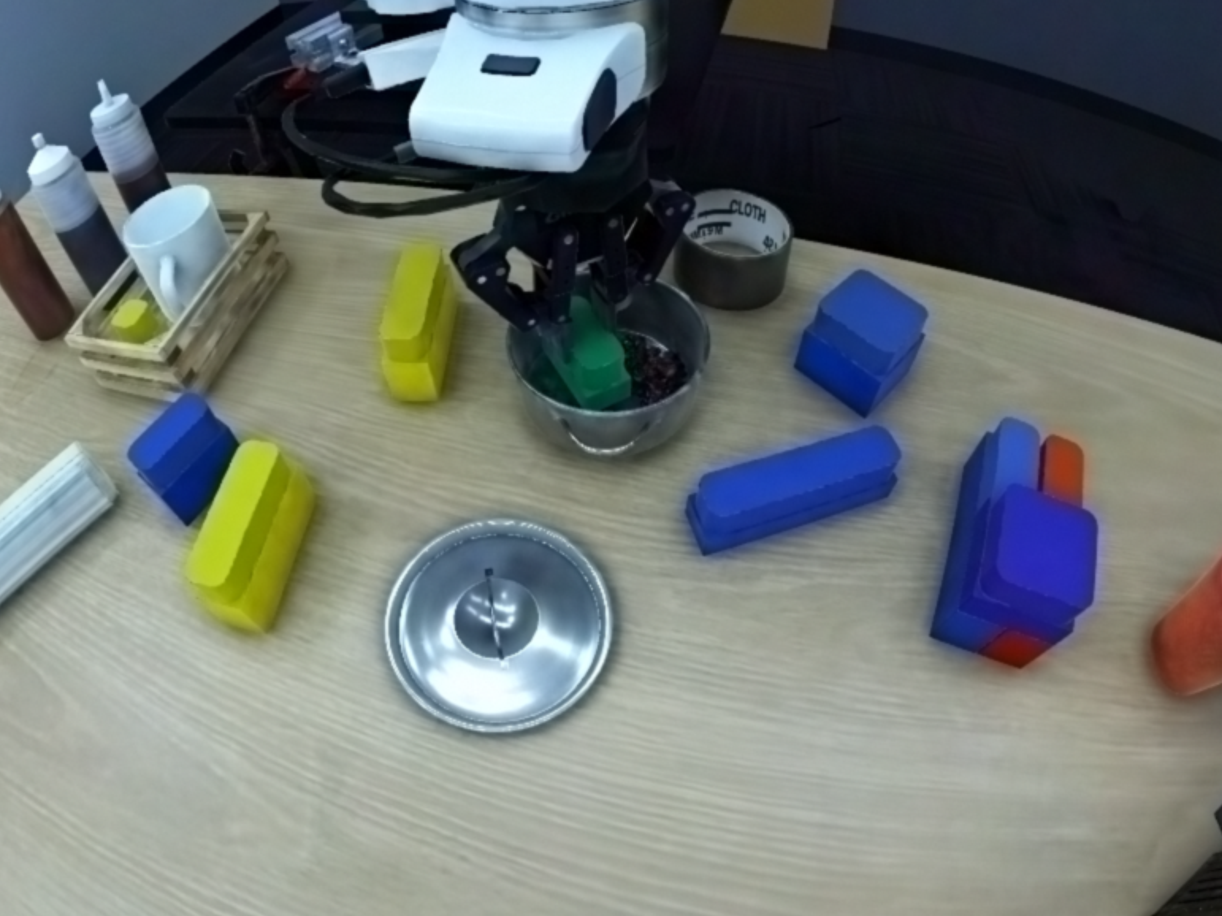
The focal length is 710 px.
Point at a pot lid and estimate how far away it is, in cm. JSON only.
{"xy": [463, 626], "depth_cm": 35.3}
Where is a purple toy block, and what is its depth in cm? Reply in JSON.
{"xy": [1021, 531], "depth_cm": 29.4}
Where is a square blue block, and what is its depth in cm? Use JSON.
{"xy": [878, 328], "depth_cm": 40.9}
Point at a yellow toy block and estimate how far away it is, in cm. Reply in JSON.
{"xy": [274, 496], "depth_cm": 36.6}
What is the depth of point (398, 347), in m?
0.425
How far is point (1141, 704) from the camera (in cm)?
29.3
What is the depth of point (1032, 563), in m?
0.283
